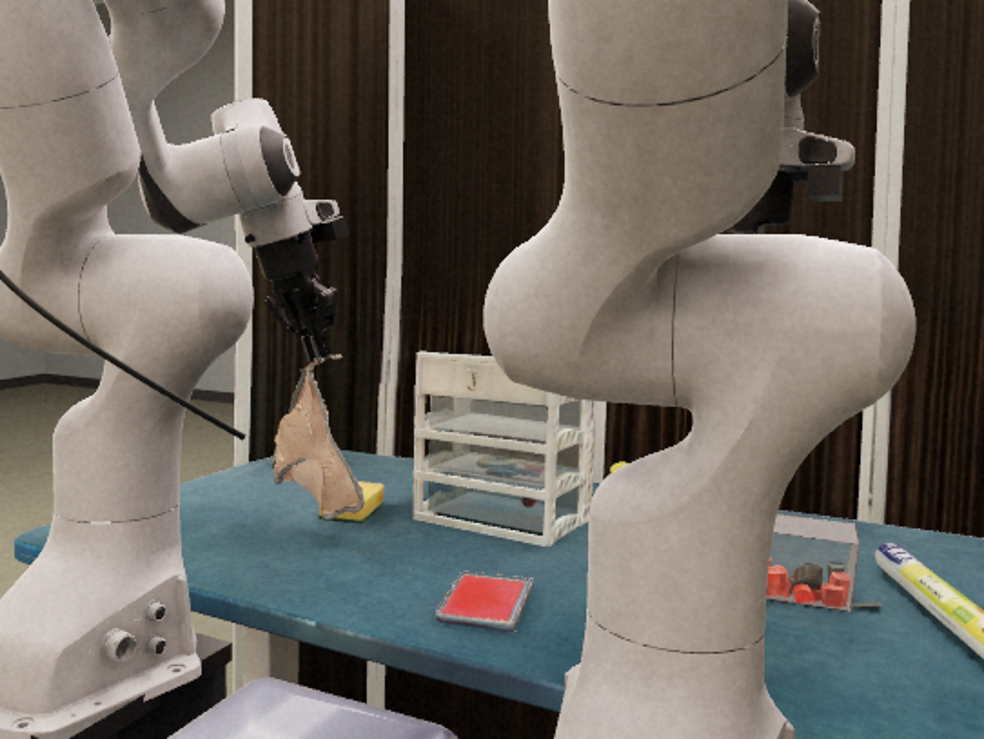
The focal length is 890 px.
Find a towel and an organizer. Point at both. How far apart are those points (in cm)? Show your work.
Towel: at (316, 472), depth ≈ 119.9 cm
Organizer: at (538, 453), depth ≈ 117.5 cm
Difference across the image ≈ 29.5 cm
Depth difference = 119.9 - 117.5 = 2.4 cm
Straight-line distance = √(difference across the image² + depth difference²) = √(29.5² + 2.4²) = 29.6 cm
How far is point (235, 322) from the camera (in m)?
0.763
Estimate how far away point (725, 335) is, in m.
0.508
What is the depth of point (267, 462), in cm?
162.9
